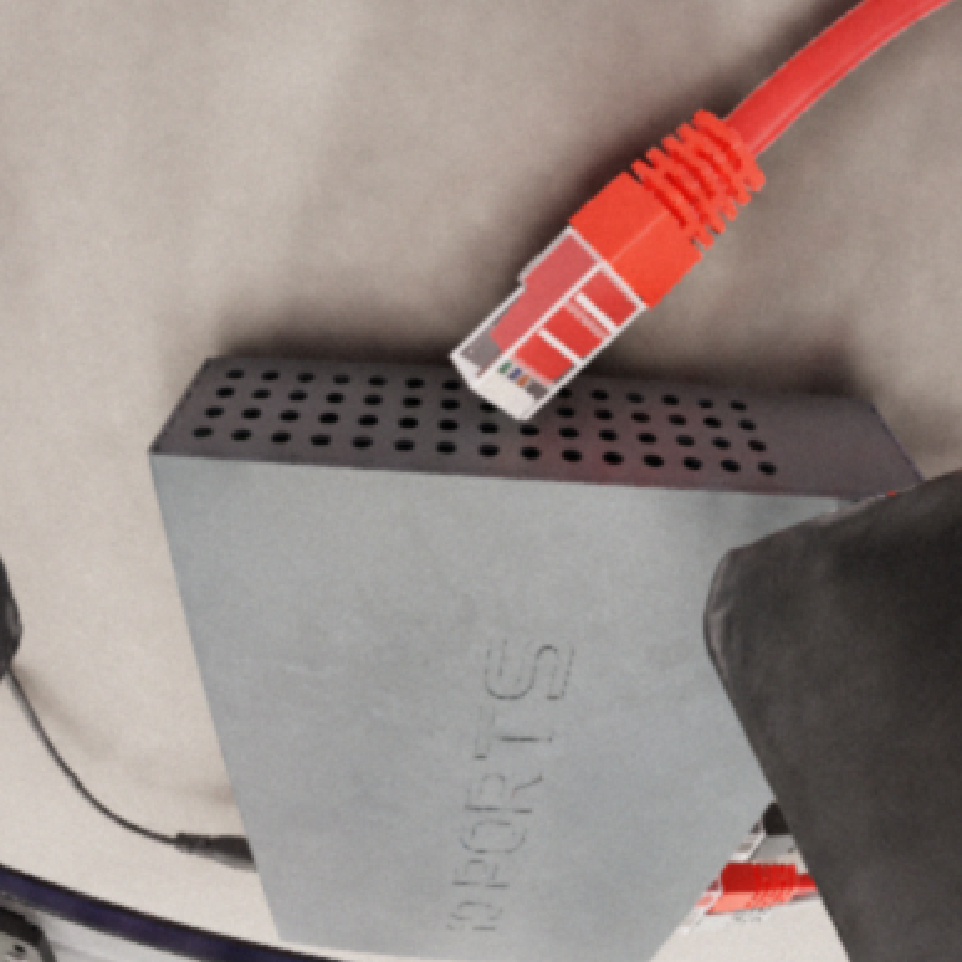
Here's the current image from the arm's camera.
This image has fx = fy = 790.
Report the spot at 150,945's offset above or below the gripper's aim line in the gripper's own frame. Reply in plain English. The up/down move of the end effector in its own frame that lines it up with the spot at 150,945 is 26.8 centimeters down.
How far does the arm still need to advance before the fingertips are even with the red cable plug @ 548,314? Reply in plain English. Depth-wise, along the approach, the red cable plug @ 548,314 lies in front of the fingers by 2.1 centimeters.
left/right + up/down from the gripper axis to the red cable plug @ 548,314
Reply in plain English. The in-plane displacement from the gripper axis to the red cable plug @ 548,314 amounts to 2.2 centimeters right and 1.5 centimeters up.
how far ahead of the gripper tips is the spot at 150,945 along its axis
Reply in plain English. The forward offset of the spot at 150,945 from the gripper's fingertips along the tool axis is 8.5 centimeters.
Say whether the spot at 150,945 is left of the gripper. Yes
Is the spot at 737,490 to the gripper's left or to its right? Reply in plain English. Horizontally, the spot at 737,490 is offset from the gripper to the right.
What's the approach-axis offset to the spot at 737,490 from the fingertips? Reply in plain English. The along-axis distance from the fingertips to the spot at 737,490 works out to 1.1 centimeters.
